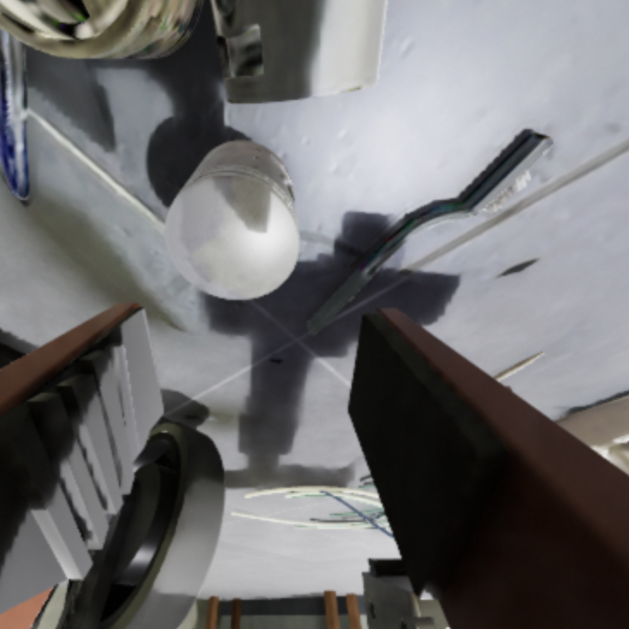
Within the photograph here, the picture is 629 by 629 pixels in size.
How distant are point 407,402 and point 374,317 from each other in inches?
0.80

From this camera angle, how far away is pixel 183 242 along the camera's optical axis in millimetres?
108

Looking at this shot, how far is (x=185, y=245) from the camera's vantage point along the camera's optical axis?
4.30 inches

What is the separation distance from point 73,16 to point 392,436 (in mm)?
162

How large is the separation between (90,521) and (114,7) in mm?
128

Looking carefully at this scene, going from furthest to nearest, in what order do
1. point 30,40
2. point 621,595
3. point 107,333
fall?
1. point 30,40
2. point 107,333
3. point 621,595

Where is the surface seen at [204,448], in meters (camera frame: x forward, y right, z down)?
(0.260, -0.116, 0.136)

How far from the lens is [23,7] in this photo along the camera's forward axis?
0.229ft

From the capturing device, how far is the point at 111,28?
0.067 metres

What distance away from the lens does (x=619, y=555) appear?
0.068ft

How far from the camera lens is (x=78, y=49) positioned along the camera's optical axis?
0.067m

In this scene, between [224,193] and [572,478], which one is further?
[224,193]

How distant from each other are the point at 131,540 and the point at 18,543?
0.965 ft

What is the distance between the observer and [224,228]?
10.5 cm

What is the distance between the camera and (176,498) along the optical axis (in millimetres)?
214

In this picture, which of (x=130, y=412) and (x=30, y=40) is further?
(x=30, y=40)

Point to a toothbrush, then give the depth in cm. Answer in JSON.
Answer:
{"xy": [9, 107], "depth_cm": 10.9}

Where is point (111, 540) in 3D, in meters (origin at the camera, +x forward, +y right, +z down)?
(0.203, -0.174, 0.192)
